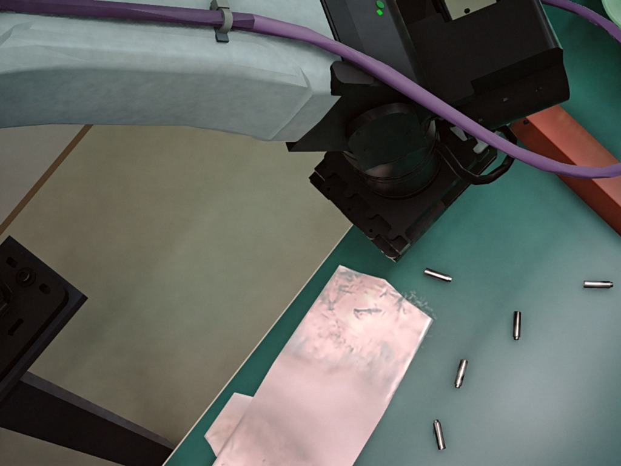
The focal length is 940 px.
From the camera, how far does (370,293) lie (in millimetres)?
712

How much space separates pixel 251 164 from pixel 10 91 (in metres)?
1.22

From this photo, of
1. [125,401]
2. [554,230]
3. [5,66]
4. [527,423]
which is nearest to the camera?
[5,66]

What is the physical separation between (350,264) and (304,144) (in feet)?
0.95

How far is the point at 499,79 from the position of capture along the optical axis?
0.48 metres

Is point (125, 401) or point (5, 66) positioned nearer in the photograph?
point (5, 66)

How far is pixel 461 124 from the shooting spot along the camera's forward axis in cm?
42.4

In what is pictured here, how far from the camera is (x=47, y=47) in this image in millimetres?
332

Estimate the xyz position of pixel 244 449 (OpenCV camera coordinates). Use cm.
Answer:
(-4.8, 15.7, 68.0)

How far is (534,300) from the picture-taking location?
703 mm

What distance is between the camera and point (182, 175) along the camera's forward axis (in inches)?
61.38

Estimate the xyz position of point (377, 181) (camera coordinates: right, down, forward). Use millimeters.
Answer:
(40, -30, 552)

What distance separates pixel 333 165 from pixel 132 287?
953 mm

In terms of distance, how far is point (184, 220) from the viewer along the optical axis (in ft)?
5.03

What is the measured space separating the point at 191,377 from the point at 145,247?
0.23 m

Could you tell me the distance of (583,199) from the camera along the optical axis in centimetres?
72.2

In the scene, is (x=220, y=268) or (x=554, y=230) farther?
(x=220, y=268)
